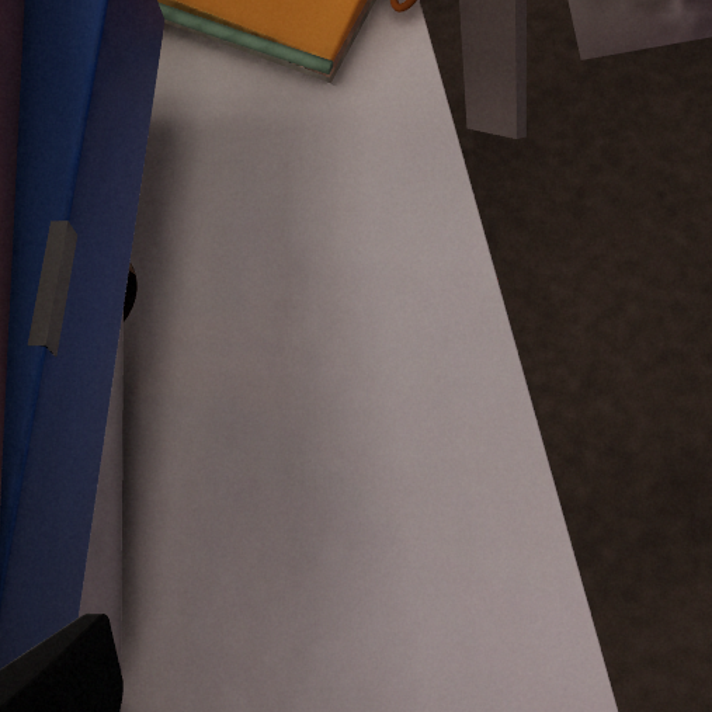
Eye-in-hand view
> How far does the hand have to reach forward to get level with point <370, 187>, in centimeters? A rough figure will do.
~36 cm
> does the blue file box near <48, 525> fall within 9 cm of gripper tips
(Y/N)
N
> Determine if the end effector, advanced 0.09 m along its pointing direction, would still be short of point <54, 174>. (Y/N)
Y
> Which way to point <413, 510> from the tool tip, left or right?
left
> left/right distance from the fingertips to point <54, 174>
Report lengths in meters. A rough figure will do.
left by 0.13 m
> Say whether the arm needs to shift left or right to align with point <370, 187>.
left
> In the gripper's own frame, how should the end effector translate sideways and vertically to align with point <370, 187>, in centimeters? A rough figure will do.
left by 4 cm, then down by 5 cm
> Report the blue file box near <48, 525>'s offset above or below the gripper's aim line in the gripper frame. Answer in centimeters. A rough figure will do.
down by 8 cm
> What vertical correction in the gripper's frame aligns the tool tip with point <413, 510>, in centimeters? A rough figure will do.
down by 15 cm
